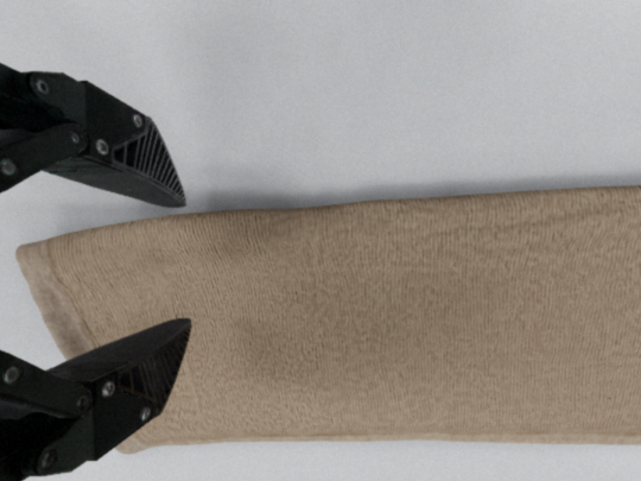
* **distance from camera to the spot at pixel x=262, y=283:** 21.6 centimetres.
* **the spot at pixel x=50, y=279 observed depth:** 20.9 centimetres.
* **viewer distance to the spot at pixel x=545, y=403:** 22.1 centimetres.
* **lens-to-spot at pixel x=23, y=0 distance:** 19.0 centimetres.
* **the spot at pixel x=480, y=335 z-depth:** 21.1 centimetres.
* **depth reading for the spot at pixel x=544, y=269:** 19.3 centimetres.
